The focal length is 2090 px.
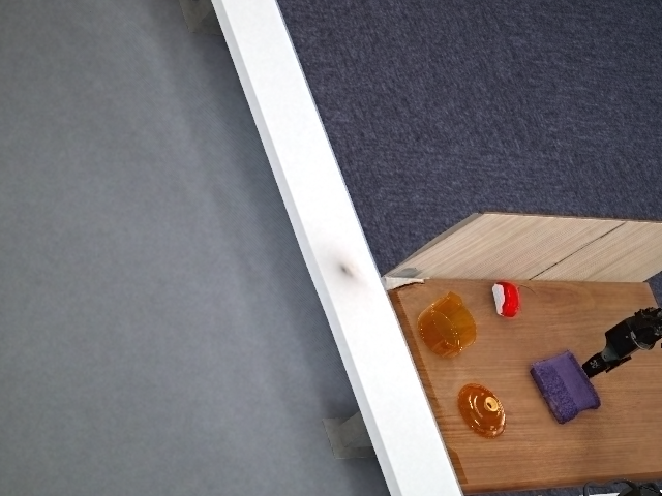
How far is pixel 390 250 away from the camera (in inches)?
166.69

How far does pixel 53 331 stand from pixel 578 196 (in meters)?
2.265

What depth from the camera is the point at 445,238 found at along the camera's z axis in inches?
118.75

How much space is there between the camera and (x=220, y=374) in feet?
9.140

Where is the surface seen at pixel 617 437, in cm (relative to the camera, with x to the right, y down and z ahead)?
(43.9, 29.1, 320.5)

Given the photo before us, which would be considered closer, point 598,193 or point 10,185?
point 10,185

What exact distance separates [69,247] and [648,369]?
1057mm

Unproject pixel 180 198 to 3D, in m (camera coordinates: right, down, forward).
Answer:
(-0.210, -0.069, 2.912)

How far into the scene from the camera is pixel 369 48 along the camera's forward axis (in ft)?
14.890

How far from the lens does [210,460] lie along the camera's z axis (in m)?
2.697

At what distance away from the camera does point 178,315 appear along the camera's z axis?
2795mm

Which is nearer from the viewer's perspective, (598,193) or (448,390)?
(448,390)

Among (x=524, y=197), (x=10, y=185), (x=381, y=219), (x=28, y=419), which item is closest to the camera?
(x=28, y=419)

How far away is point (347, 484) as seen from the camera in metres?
2.820

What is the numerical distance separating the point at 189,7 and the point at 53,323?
672mm

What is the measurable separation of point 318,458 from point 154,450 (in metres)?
0.264

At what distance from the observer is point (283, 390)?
284.0cm
